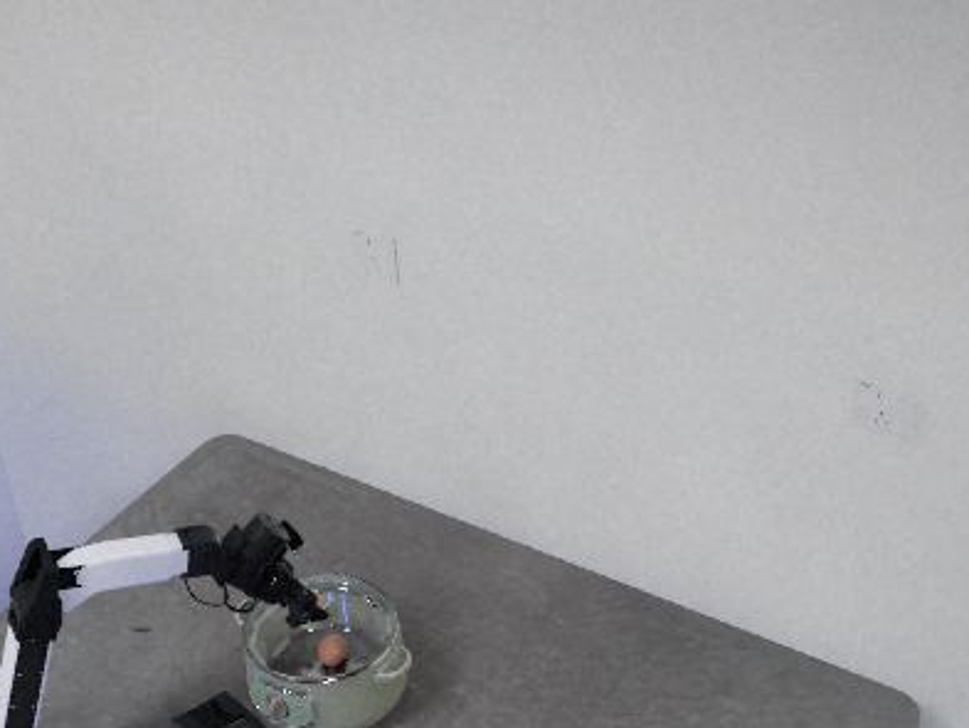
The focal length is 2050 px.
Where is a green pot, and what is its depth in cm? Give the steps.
Location: (336, 711)
Edges: (253, 700), (406, 671)
Apparent span = sqrt((406 - 253)**2 + (700 - 671)**2) = 156 px
True span ~ 24.1 cm
Depth = focal length * true span / apparent span = 2050 * 24.1 / 156 = 316.7 cm
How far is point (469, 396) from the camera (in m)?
3.284
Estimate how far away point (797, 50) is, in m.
2.513
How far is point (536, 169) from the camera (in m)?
2.904
